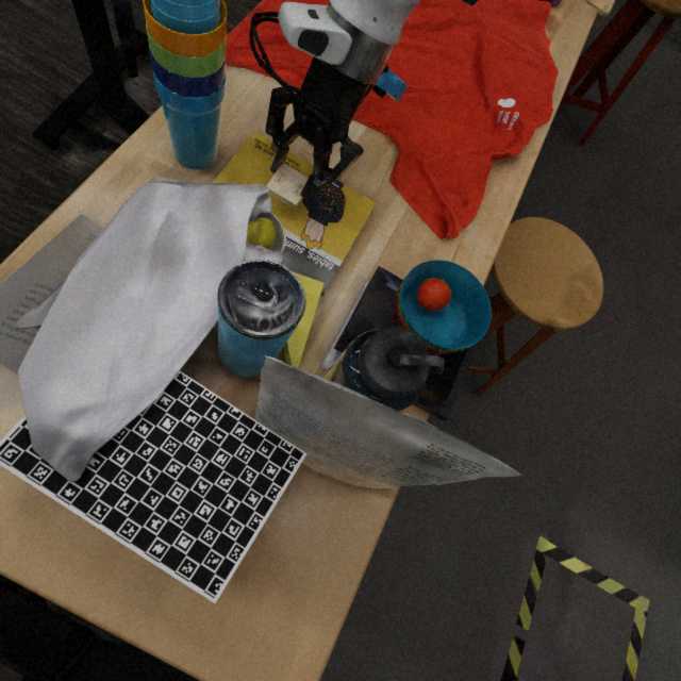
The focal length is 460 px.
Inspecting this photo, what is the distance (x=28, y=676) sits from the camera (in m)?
0.933

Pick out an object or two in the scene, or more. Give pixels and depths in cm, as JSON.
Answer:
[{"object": "white crumpled cloth", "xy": [106, 352], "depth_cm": 48.4}, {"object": "curved grey sheet", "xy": [333, 442], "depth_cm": 46.3}, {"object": "checkered board", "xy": [173, 502], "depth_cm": 46.0}]

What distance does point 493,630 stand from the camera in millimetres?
1571

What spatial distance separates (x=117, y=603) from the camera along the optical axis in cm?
50.3

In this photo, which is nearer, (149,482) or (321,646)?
(149,482)

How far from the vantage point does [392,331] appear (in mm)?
463

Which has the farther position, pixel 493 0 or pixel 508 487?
pixel 508 487

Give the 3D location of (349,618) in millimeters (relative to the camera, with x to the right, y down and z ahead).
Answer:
(29, 886, 1480)

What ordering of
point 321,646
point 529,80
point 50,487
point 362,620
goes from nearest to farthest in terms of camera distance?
1. point 50,487
2. point 321,646
3. point 529,80
4. point 362,620

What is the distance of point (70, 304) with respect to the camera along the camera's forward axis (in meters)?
0.503

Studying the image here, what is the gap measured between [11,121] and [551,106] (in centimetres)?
189.2

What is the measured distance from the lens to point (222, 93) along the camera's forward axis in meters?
0.603

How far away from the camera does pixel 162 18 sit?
497mm

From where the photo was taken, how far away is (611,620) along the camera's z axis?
1.678m

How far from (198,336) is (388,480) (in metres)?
0.261

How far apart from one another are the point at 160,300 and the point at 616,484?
1.981 meters

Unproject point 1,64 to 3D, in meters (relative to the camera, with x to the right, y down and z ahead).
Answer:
(-1.330, -1.083, 1.823)

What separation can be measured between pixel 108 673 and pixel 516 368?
5.445ft
